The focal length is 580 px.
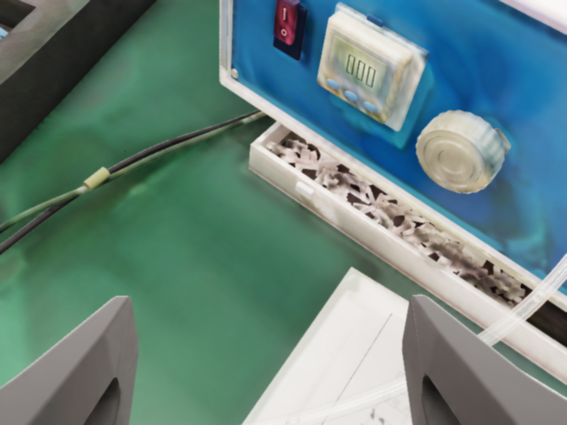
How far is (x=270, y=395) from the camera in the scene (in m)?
0.223

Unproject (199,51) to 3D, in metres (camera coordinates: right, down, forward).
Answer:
(-0.048, -0.092, 0.331)

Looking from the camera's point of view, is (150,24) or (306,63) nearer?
(306,63)

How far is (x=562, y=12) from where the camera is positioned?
152 millimetres

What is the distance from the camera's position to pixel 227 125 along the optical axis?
0.980ft

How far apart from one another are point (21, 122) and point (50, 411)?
23.6 centimetres

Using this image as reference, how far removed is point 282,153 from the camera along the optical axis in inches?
10.89

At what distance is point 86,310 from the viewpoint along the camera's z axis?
0.237 metres

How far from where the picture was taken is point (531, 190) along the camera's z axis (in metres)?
0.198

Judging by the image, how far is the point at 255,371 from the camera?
0.754ft

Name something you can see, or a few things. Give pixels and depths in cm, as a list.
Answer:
- white record papers (335,339): 23.9 cm

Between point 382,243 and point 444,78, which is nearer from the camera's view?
point 444,78

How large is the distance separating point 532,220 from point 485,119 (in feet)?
0.139

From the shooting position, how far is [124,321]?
102 millimetres

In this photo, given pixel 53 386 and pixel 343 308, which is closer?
pixel 53 386

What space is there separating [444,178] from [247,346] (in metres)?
0.106

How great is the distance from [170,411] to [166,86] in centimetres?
17.2

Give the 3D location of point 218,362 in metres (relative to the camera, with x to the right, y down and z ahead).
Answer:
(-0.026, 0.059, 0.230)
